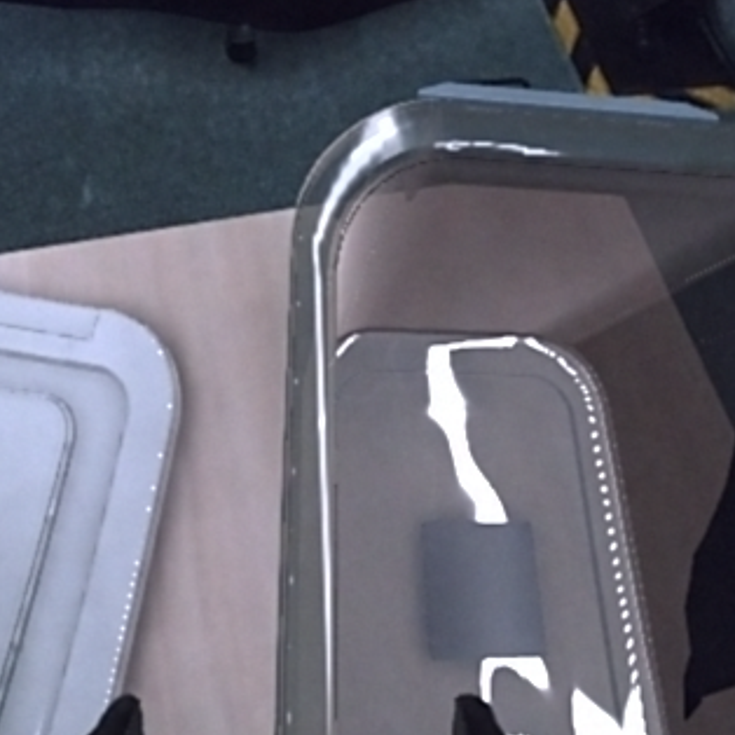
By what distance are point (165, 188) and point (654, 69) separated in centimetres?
99.4

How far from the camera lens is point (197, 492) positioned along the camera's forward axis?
0.721 feet

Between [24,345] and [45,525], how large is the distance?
6.6 cm

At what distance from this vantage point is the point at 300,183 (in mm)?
916

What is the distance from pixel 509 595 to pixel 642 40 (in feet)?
4.194

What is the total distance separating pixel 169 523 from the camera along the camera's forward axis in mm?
215

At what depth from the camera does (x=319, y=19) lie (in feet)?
3.168

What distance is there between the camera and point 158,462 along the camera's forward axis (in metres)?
0.206

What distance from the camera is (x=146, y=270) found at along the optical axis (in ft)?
0.761

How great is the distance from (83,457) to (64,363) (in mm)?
36

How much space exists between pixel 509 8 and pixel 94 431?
4.065 ft

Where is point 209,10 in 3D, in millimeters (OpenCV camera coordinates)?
(-289, -649, 915)

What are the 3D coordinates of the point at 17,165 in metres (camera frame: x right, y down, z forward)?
(-0.566, -0.326, 0.812)

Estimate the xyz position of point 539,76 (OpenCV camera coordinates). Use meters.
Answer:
(0.329, -0.575, 1.078)

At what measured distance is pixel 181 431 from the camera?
223 millimetres

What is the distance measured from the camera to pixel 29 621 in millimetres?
192

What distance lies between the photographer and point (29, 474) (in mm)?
196
